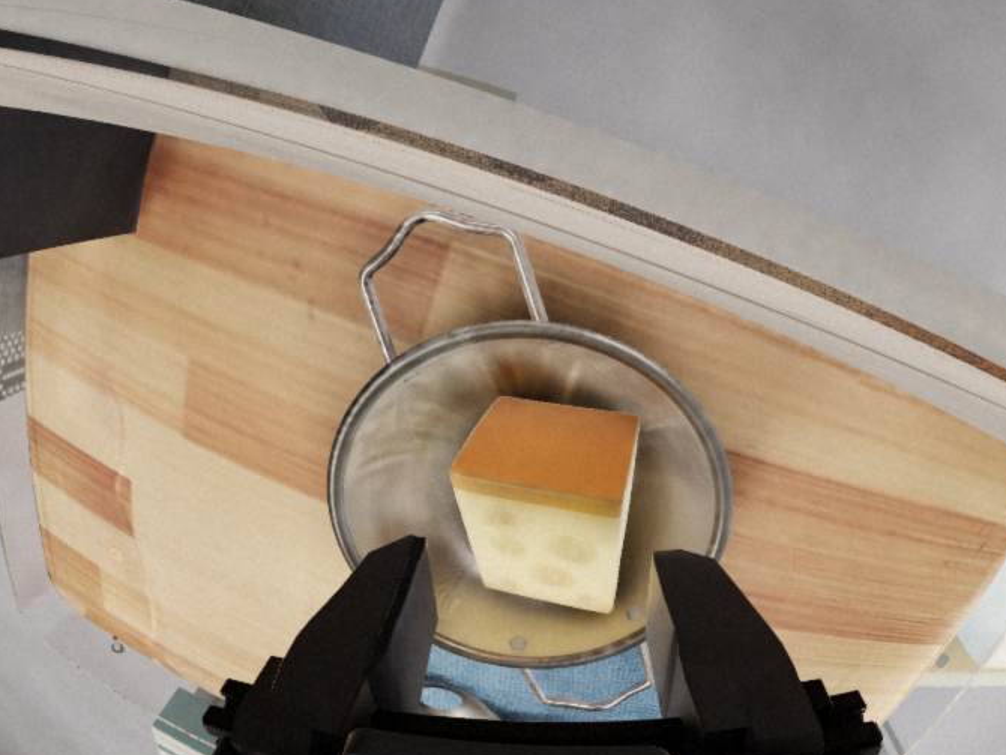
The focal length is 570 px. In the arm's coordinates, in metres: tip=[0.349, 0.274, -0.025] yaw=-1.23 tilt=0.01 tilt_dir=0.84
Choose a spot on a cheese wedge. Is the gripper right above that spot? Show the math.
Cheese wedge: at (572, 517)
Going straight down, the gripper lands at: (548, 534)
Error right in the image ≈ 0.006 m
Error up in the image ≈ 0.010 m
Image right, in the arm's axes = (cos(yaw), sin(yaw)) = (cos(-1.23), sin(-1.23)) = (0.334, -0.942)
Image up, in the arm's axes = (-sin(yaw), cos(yaw)) = (0.942, 0.334)
Move = error right × image right + error up × image up = 0.006 × (0.334, -0.942) + 0.010 × (0.942, 0.334) = (0.011, -0.002) m
Goal = tip + move = (0.349, 0.274) + (0.011, -0.002) = (0.360, 0.272) m
Length of the move = √(0.011² + (-0.002)²) = 0.011 m
Lined up (within 0.02 m)? 0.011 < 0.02, so yes
